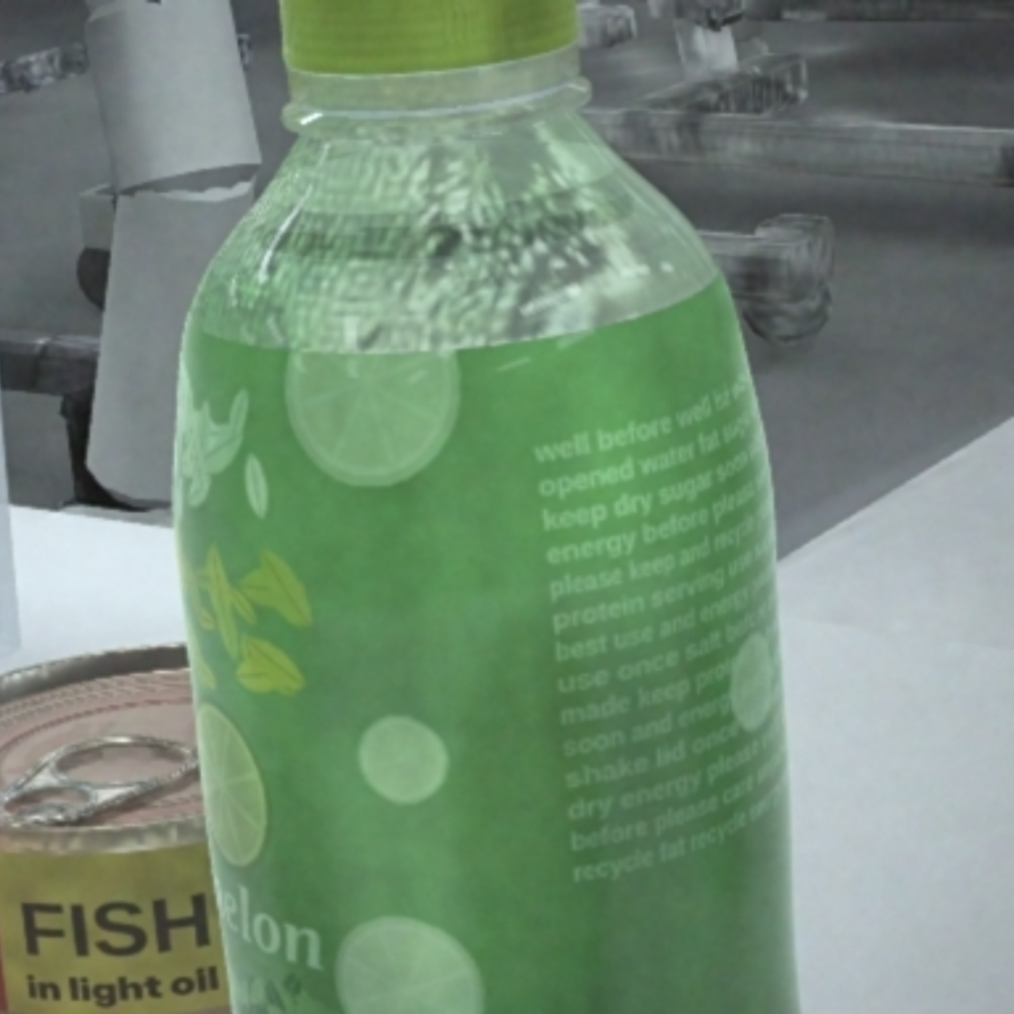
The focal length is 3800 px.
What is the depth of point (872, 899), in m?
0.530
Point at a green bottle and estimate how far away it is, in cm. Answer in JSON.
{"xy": [571, 421], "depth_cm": 37.0}
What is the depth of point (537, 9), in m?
0.376
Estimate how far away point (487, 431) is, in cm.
36.8
